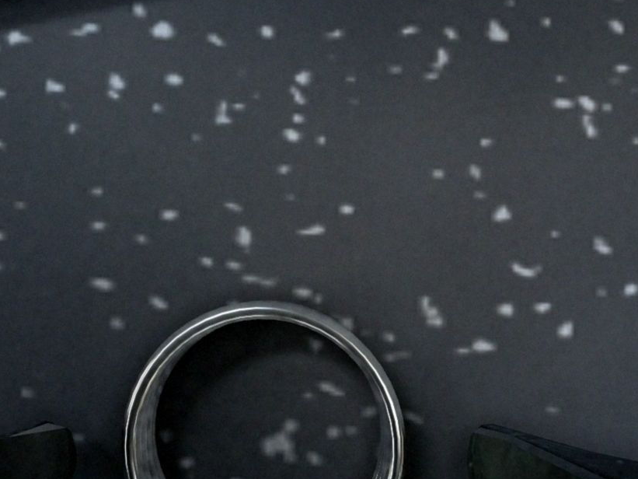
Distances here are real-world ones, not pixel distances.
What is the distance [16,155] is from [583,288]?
13.6cm

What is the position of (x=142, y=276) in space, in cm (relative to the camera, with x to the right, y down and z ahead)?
(-4.1, 0.9, 14.6)

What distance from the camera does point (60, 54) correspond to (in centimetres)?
14.9

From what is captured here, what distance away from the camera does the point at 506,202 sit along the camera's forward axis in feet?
0.489

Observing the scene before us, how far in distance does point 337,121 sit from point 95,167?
5.8 centimetres

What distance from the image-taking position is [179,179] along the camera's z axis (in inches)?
5.82

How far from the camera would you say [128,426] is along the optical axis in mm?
128

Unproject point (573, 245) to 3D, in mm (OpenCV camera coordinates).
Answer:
(59, 1, 149)

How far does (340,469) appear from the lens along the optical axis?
145mm

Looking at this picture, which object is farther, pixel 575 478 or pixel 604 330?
pixel 604 330

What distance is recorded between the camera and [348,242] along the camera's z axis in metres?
0.148

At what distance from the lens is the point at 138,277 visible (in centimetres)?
14.6

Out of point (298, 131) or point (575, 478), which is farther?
point (298, 131)

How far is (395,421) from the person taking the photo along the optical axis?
126 mm

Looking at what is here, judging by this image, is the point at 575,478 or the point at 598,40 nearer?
the point at 575,478

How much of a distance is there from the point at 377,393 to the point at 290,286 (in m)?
0.033

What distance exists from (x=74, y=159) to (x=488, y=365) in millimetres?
108

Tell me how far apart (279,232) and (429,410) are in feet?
0.176

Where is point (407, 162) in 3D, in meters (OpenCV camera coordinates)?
(0.021, -0.018, 0.149)

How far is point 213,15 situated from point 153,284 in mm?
66

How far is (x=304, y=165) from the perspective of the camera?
14.9 cm
